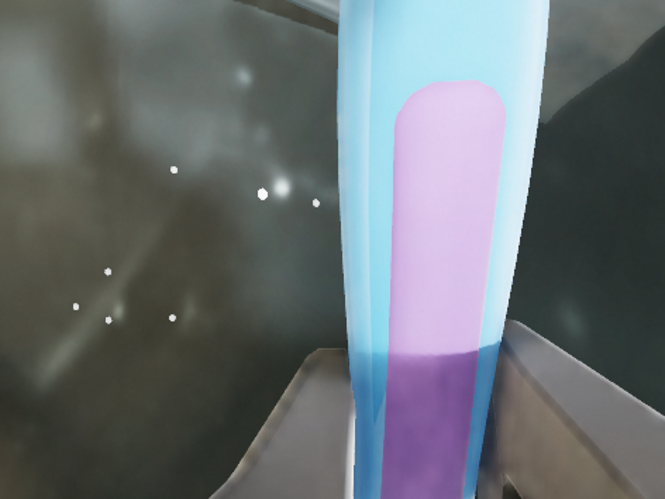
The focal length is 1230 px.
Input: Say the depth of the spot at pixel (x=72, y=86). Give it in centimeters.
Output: 31.0
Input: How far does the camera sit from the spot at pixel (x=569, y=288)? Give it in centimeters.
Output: 22.7
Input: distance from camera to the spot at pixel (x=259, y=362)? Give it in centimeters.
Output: 29.8
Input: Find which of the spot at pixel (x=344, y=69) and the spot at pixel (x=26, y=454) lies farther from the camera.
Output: spot at pixel (x=26, y=454)
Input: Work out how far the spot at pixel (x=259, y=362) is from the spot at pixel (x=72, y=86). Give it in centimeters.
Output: 8.5
